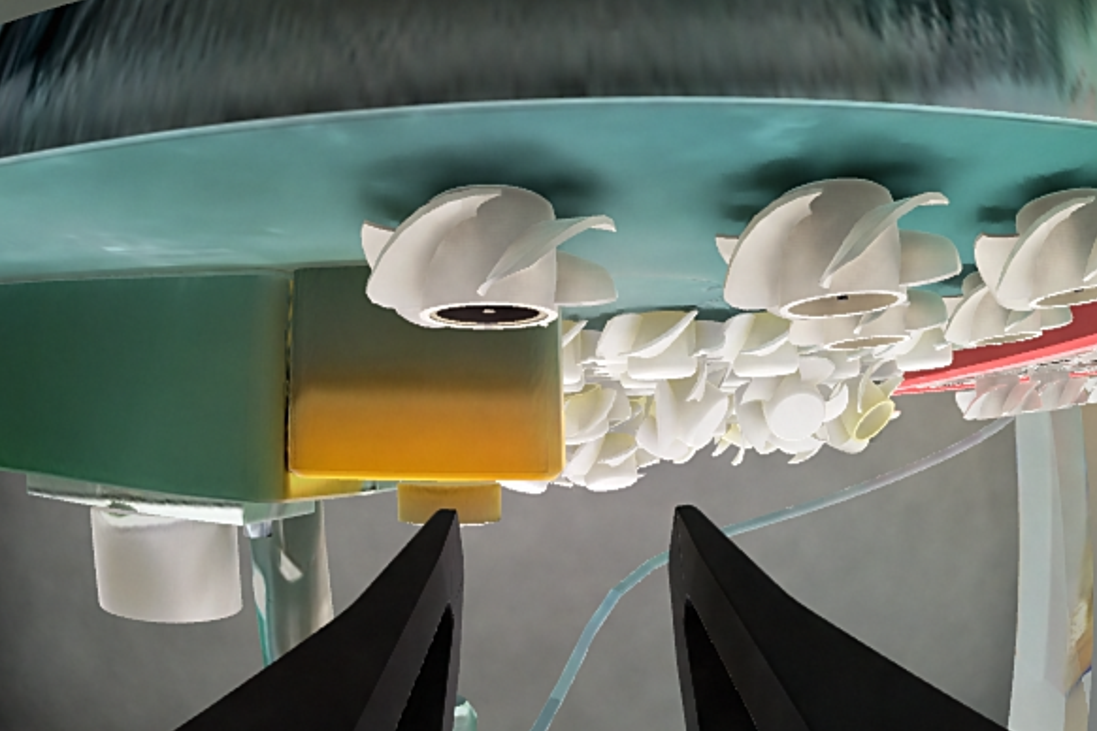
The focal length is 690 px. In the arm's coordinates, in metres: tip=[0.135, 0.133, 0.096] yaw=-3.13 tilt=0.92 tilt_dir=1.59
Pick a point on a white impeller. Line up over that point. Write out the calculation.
White impeller: pixel (451, 253)
Where the gripper would land: (559, 226)
Gap right in the image ≈ -0.018 m
Gap up in the image ≈ 0.002 m
Image right, in the arm's axes = (cos(yaw), sin(yaw)) = (cos(-3.13), sin(-3.13)) = (-1.000, -0.012)
Image up, in the arm's axes = (-sin(yaw), cos(yaw)) = (0.012, -1.000)
Move = gap right × image right + gap up × image up = -0.018 × (-1.000, -0.012) + 0.002 × (0.012, -1.000) = (0.018, -0.002) m
Goal = tip + move = (0.135, 0.133) + (0.018, -0.002) = (0.153, 0.131) m
Distance to move = √(0.018² + (-0.002)²) = 0.018 m
Lined up already (within 0.02 m)? 0.018 < 0.02, so yes
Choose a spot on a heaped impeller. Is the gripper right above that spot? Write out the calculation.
Heaped impeller: pixel (794, 413)
Where the gripper would land: (559, 226)
Gap right in the image ≈ 0.092 m
Gap up in the image ≈ -0.149 m
Image right, in the arm's axes = (cos(yaw), sin(yaw)) = (cos(-3.13), sin(-3.13)) = (-1.000, -0.012)
Image up, in the arm's axes = (-sin(yaw), cos(yaw)) = (0.012, -1.000)
Move = gap right × image right + gap up × image up = 0.092 × (-1.000, -0.012) + (-0.149) × (0.012, -1.000) = (-0.094, 0.148) m
Goal = tip + move = (0.135, 0.133) + (-0.094, 0.148) = (0.041, 0.281) m
Distance to move = √((-0.094)² + 0.148²) = 0.175 m
Lined up (within 0.02 m)? 0.175 ≥ 0.02, so no
